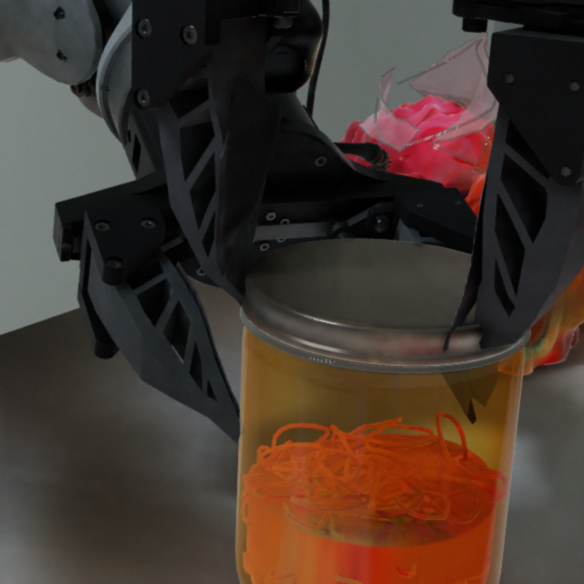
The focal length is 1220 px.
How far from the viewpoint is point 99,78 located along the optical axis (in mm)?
498

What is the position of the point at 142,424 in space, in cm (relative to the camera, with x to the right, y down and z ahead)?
(-6.0, 5.3, 49.2)

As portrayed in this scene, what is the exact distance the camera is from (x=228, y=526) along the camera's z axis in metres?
0.420

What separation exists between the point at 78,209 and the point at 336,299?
12.5 cm

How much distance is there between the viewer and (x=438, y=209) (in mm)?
439

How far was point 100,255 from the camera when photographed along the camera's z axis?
1.270 ft

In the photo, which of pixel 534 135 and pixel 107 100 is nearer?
pixel 534 135

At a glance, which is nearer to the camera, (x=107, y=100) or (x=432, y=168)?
(x=107, y=100)

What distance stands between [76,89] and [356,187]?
0.161 meters

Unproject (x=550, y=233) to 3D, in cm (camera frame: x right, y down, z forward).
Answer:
(6.2, -1.4, 29.3)

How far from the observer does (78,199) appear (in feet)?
1.388

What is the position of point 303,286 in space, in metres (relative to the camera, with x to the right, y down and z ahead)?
(0.003, -0.002, 0.342)

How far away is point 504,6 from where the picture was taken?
28.6cm

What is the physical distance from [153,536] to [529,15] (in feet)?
0.721

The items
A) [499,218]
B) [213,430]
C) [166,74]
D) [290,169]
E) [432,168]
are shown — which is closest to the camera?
[499,218]

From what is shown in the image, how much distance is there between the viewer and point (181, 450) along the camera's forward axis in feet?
1.550

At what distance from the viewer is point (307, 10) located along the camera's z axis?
416 mm

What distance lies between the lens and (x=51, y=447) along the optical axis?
1.541 ft

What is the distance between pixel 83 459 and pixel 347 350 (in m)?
0.177

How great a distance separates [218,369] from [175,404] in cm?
14.4

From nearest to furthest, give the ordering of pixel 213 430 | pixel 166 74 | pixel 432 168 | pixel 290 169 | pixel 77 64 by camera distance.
1. pixel 166 74
2. pixel 290 169
3. pixel 213 430
4. pixel 77 64
5. pixel 432 168

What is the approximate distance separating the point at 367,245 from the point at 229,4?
9.2cm

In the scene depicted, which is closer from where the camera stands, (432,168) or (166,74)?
(166,74)
